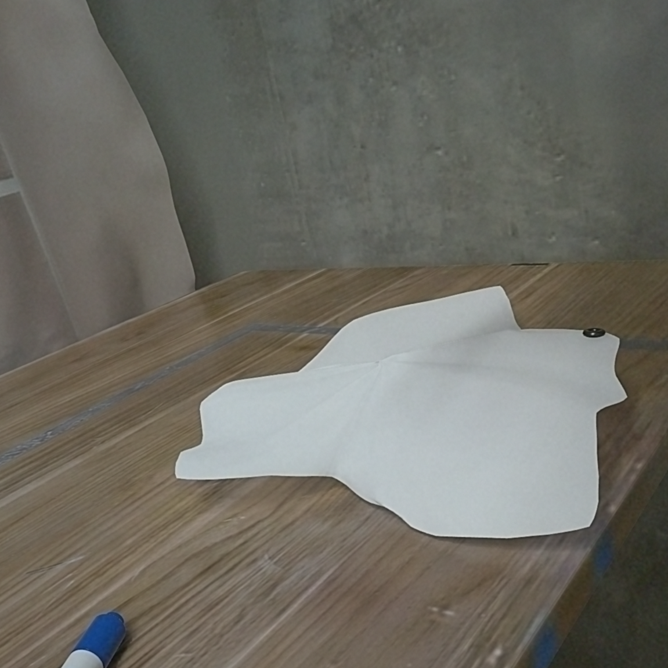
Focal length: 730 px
Query: Next: the white cloth near x=428, y=422 or point x=271, y=14, which is closer to the camera?
Result: The white cloth near x=428, y=422.
Query: Guess how far point x=127, y=527 is from the lens.
Result: Approx. 18.1 inches.
Query: Give me the range from the camera to point x=320, y=263.
Result: Approx. 41.4 inches.
Query: checking depth order, point x=259, y=430 or point x=192, y=422 nearer the camera?
Result: Point x=259, y=430.
Query: Which one is farther, camera-wise: point x=657, y=249 or point x=104, y=608?
Result: Point x=657, y=249.
Query: What is the Euclidean distance between point x=104, y=608 and the white cloth near x=428, y=422?
Result: Approx. 8.2 inches.
